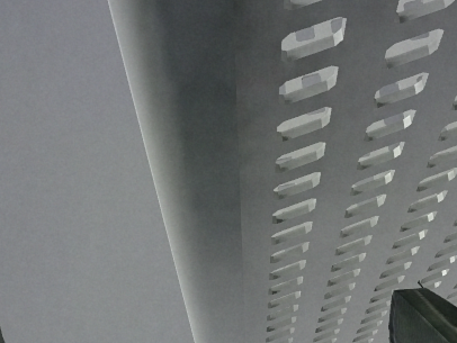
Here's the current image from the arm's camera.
quick check: the point at column 285, row 205 left or right of the tool tip
For the point at column 285, row 205, it's right.
